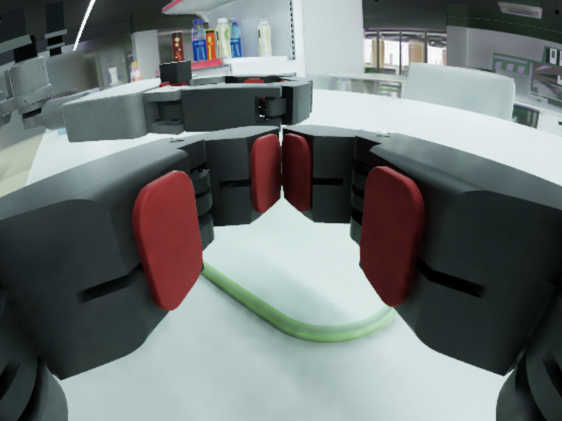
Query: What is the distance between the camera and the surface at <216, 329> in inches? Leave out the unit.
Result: 6.0
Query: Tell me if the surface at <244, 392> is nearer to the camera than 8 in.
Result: yes
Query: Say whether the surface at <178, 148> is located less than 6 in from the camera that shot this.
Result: yes
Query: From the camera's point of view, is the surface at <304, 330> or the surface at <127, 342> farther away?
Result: surface at <304, 330>
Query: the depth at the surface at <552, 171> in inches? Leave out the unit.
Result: 13.0
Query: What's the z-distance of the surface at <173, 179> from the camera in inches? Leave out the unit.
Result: 2.7
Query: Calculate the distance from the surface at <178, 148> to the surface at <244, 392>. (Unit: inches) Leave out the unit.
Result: 4.4
